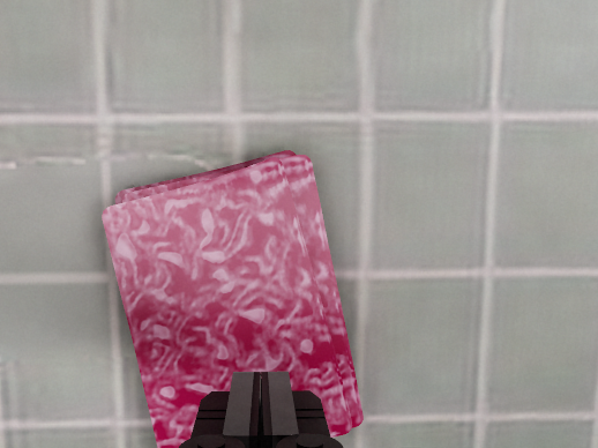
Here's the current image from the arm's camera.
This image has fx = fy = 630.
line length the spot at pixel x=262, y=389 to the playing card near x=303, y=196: 0.07 meters
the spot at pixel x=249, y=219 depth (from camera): 0.18 meters
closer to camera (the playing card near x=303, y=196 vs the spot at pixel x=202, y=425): The spot at pixel x=202, y=425
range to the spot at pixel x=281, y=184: 0.18 meters
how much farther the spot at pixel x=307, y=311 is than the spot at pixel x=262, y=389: 0.05 meters
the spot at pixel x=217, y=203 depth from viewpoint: 0.18 meters
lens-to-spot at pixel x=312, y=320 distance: 0.19 meters
